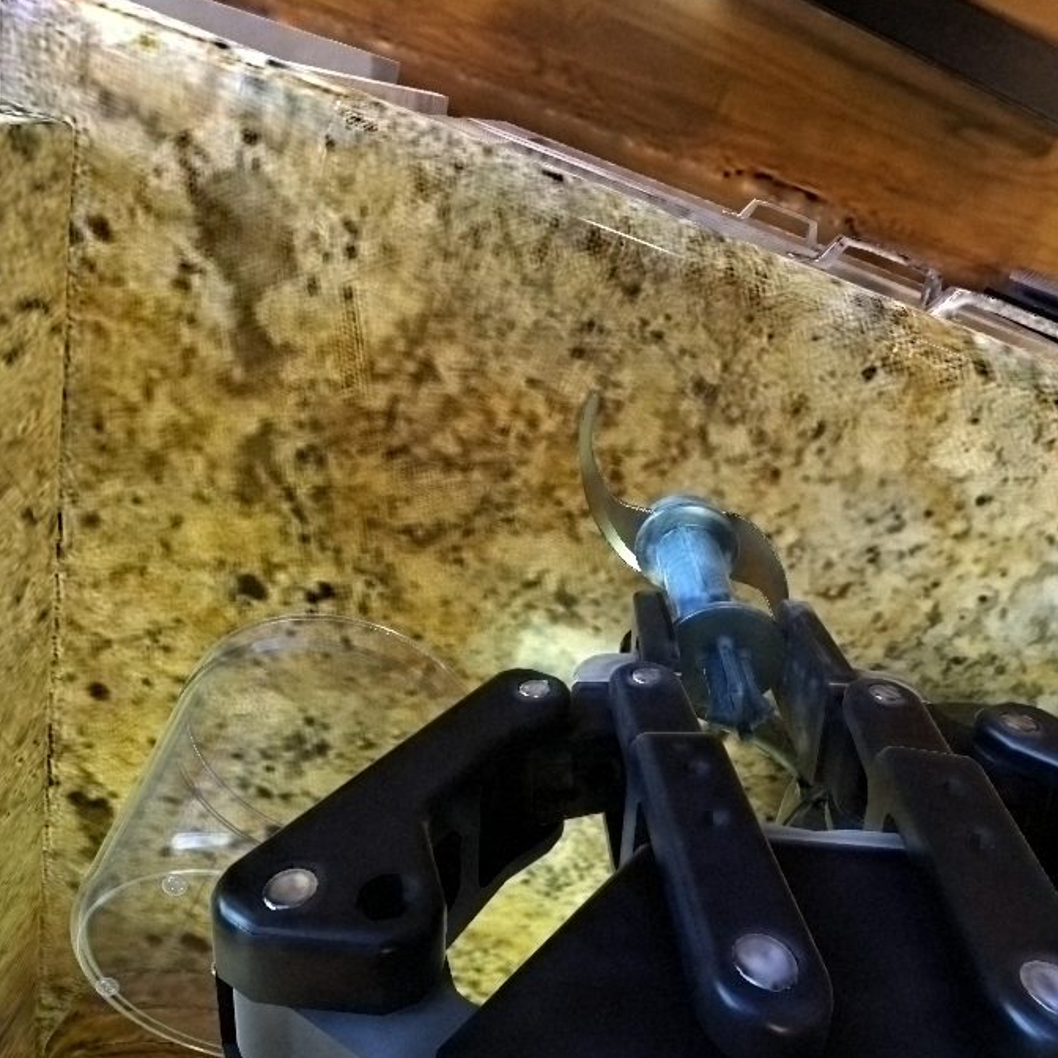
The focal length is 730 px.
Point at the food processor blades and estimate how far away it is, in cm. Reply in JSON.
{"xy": [693, 551], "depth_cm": 18.2}
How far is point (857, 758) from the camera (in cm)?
12.0
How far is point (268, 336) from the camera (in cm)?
24.7
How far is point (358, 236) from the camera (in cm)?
23.2
